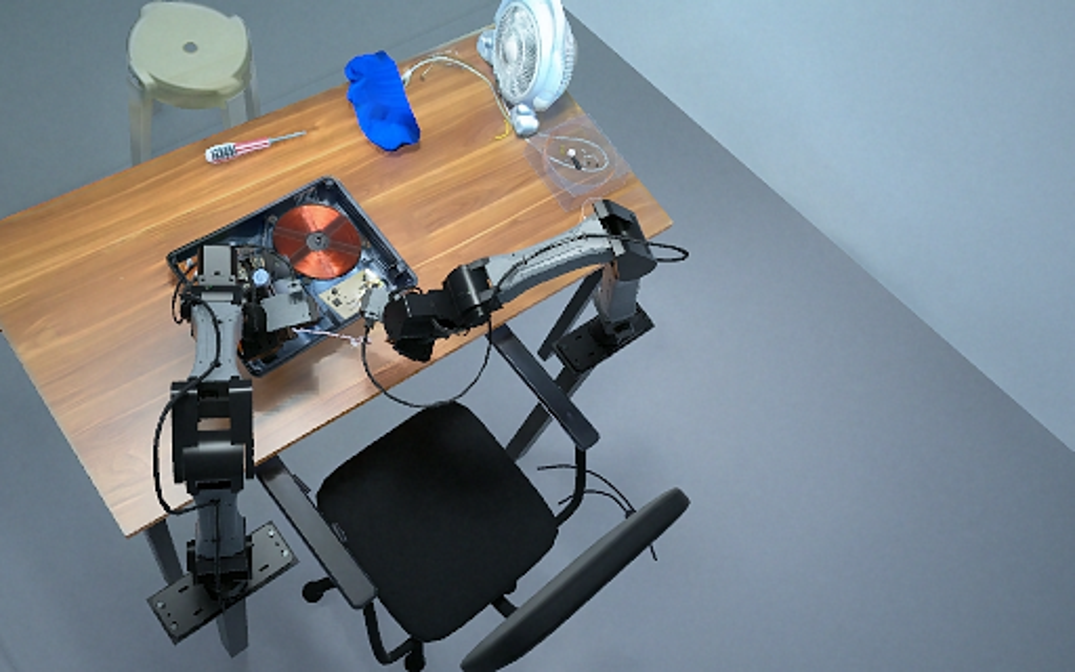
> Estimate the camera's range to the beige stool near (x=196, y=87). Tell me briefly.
Estimated at 6.9 feet.
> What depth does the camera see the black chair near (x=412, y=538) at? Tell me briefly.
The black chair near (x=412, y=538) sits about 5.9 feet away.
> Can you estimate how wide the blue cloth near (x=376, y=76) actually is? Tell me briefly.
I'd put it at 0.4 feet.
